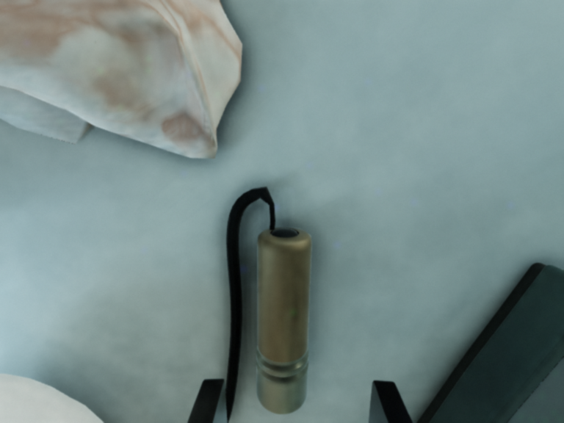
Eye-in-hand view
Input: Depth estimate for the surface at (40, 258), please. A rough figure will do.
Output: 13 cm.
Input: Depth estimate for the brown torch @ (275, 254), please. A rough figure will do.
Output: 11 cm.
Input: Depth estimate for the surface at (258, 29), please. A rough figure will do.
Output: 11 cm.
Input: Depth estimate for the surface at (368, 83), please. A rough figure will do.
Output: 12 cm.
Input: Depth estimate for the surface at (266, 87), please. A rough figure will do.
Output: 12 cm.
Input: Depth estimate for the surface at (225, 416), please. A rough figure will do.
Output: 9 cm.
